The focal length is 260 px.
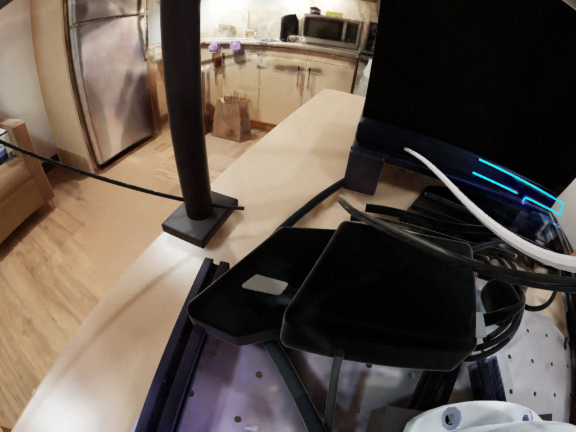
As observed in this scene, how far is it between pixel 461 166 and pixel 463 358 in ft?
0.856

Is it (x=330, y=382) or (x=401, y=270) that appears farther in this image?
(x=401, y=270)

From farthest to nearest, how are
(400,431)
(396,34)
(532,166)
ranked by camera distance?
(532,166) → (396,34) → (400,431)

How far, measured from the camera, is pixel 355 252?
200 mm

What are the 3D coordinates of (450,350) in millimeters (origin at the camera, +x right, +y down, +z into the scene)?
(109, 91, 132)

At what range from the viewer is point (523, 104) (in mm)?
196

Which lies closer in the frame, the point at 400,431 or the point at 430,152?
the point at 400,431

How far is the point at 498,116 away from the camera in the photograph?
229 millimetres

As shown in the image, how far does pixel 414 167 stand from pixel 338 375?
281 millimetres

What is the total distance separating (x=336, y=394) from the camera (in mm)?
137

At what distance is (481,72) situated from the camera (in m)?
0.200

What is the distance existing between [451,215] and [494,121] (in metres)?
0.160

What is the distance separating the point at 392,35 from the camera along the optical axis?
0.220 metres

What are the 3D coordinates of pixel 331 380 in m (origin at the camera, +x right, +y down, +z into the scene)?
(0.028, 0.107, 0.142)

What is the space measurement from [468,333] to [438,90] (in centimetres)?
26.7

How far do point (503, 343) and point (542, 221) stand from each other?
0.273m

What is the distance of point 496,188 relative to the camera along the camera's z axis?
0.295m

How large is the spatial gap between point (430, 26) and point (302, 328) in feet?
1.017

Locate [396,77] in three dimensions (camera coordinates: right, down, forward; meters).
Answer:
(0.133, -0.168, 0.261)

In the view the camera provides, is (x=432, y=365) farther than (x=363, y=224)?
No

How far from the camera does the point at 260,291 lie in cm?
16.3

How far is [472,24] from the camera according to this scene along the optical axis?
0.164m

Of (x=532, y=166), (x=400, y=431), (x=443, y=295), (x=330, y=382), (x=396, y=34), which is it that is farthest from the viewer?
(x=532, y=166)
